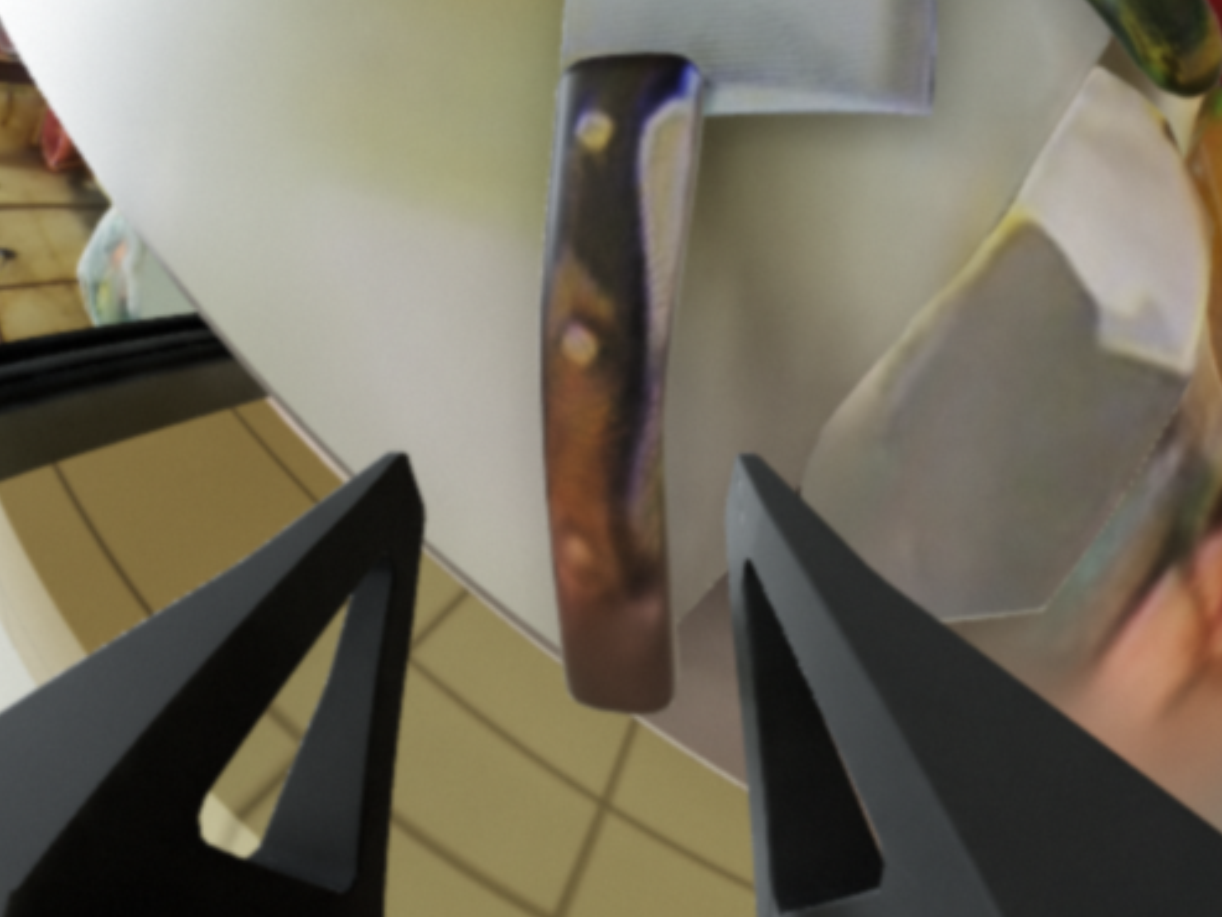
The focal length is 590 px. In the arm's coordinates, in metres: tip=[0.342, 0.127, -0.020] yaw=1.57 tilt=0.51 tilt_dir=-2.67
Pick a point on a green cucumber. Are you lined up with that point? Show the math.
Green cucumber: pixel (1143, 11)
Where the gripper would land: (617, 435)
Offset right in the image ≈ 0.116 m
Offset up in the image ≈ 0.098 m
Image right, in the arm's axes = (cos(yaw), sin(yaw)) = (cos(1.57), sin(1.57)) = (0.001, 1.000)
Image up, in the arm's axes = (-sin(yaw), cos(yaw)) = (-1.000, 0.001)
Move = offset right × image right + offset up × image up = 0.116 × (0.001, 1.000) + 0.098 × (-1.000, 0.001) = (-0.098, 0.116) m
New position = tip + move = (0.342, 0.127) + (-0.098, 0.116) = (0.244, 0.243) m
Distance to move = √((-0.098)² + 0.116²) = 0.152 m
Lined up (within 0.02 m)? 0.152 ≥ 0.02, so no
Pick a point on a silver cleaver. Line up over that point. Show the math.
Silver cleaver: pixel (695, 3)
Where the gripper would land: (617, 435)
Offset right in the image ≈ 0.014 m
Offset up in the image ≈ 0.090 m
Image right, in the arm's axes = (cos(yaw), sin(yaw)) = (cos(1.57), sin(1.57)) = (0.001, 1.000)
Image up, in the arm's axes = (-sin(yaw), cos(yaw)) = (-1.000, 0.001)
Move = offset right × image right + offset up × image up = 0.014 × (0.001, 1.000) + 0.090 × (-1.000, 0.001) = (-0.090, 0.014) m
New position = tip + move = (0.342, 0.127) + (-0.090, 0.014) = (0.252, 0.141) m
Distance to move = √((-0.090)² + 0.014²) = 0.091 m
Lined up already (within 0.02 m)? 0.091 ≥ 0.02, so no
